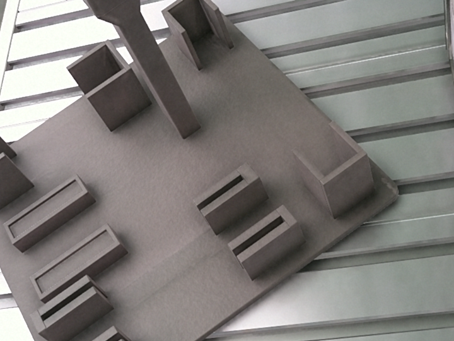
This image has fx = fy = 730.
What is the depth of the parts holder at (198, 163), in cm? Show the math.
True span ≈ 22.1 cm
Edge pixels: (1, 272), (280, 70)
Apparent span = √((280 - 1)² + (272 - 70)²) = 344 px
Depth = focal length · true span / apparent span = 730 · 22.1 / 344 = 46.9 cm
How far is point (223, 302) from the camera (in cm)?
40.3
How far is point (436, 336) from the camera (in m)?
0.366
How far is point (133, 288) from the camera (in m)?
0.425
